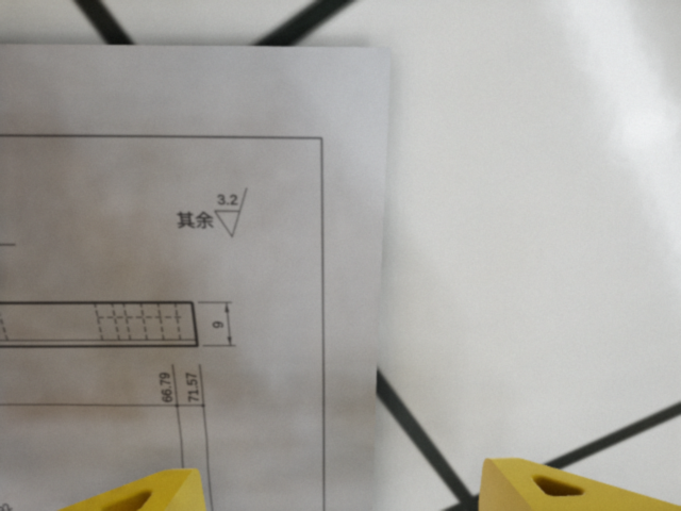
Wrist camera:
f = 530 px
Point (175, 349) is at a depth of 9.6 centimetres.
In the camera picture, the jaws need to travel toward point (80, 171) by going up.
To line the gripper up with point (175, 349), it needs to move 3.0 centimetres left.
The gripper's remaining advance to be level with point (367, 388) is 1.7 centimetres.
